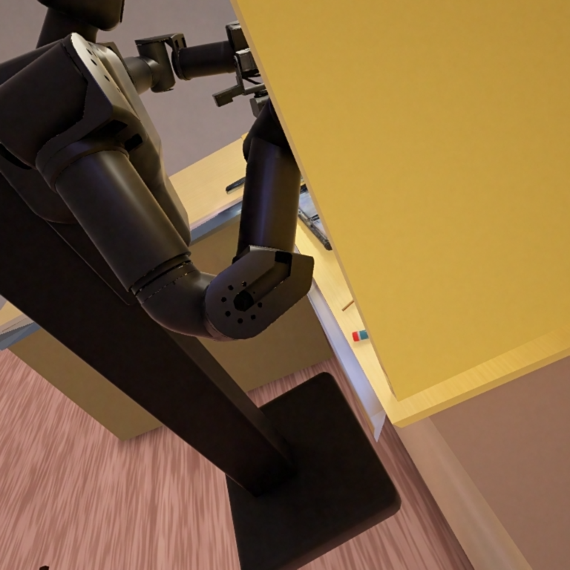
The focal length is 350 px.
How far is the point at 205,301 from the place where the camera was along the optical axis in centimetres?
35.6

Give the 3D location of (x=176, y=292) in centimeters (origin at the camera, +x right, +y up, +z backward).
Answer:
(-11.7, -0.8, -38.0)

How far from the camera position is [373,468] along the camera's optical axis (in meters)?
1.172

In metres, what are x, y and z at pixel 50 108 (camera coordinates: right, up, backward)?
(-0.242, 0.183, -0.365)

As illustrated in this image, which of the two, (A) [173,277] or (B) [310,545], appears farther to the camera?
(B) [310,545]

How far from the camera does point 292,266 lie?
39.5cm

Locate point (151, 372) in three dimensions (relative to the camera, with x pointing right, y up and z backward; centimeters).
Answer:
(-31.3, -20.7, -82.9)

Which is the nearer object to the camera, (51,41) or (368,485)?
(51,41)

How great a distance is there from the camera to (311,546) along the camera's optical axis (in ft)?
3.608

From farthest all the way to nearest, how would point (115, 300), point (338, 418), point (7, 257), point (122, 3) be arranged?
point (338, 418), point (115, 300), point (7, 257), point (122, 3)

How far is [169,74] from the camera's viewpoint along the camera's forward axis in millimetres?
997

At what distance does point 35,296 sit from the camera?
0.657 meters

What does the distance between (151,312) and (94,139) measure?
19.1 centimetres

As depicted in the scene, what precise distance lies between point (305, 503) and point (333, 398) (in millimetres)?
388

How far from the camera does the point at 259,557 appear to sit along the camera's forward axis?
1.119 meters

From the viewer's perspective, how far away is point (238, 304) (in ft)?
1.343

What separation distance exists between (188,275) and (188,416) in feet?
2.209

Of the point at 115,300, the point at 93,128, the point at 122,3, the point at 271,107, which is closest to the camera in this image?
the point at 93,128

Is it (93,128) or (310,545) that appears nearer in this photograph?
(93,128)

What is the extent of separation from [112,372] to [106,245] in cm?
52.4

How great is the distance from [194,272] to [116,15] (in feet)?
1.296

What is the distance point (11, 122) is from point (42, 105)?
0.122 feet

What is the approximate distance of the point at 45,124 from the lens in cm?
37.1
